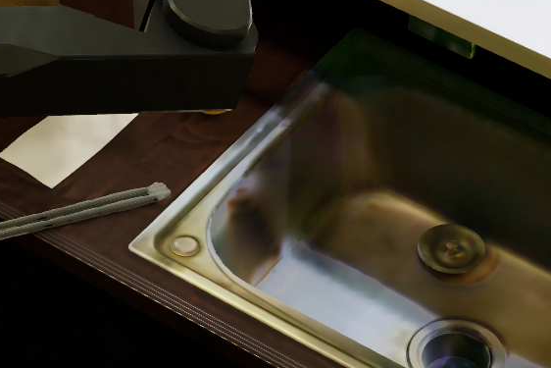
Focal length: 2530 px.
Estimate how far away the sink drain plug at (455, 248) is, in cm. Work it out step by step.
Actual span ≈ 7.9 cm
Opposite edges: (417, 248), (485, 248)
Span in pixels = 485 - 417 = 68 px
Distance from the camera = focal length * actual span / span in pixels = 2530 * 7.9 / 68 = 293.9 cm
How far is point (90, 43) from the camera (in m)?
2.207
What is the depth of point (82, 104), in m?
2.226
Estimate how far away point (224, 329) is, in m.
2.667
